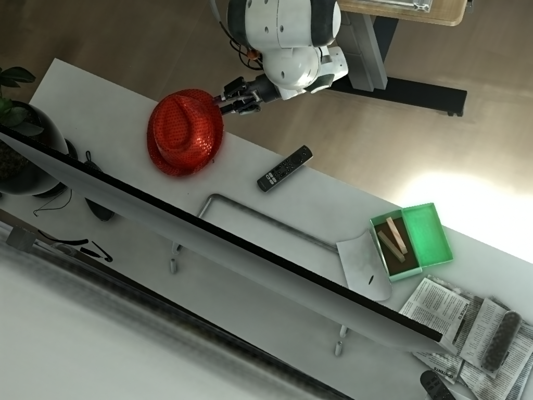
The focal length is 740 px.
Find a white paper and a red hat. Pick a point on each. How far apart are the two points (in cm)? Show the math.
White paper: at (358, 273), depth ≈ 174.0 cm
Red hat: at (194, 115), depth ≈ 187.6 cm
Difference in the image plane ≈ 55.2 cm
Depth difference = 187.6 − 174.0 = 13.6 cm
Straight-line distance = √(difference in the image plane² + depth difference²) = √(55.2² + 13.6²) = 56.9 cm
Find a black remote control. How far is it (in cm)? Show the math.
Pixel: (290, 161)
Edges: (259, 187), (309, 150)
Apparent size = √((309 − 259)² + (187 − 150)²) = 62 px
Physical size ≈ 15.6 cm
Depth = focal length × physical size ÷ apparent size = 740 × 15.6 ÷ 62 = 186.2 cm
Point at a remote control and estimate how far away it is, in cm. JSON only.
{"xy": [426, 380], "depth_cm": 151.0}
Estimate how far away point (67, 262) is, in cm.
240.4
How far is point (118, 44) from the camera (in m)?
2.839
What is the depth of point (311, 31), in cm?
138.1
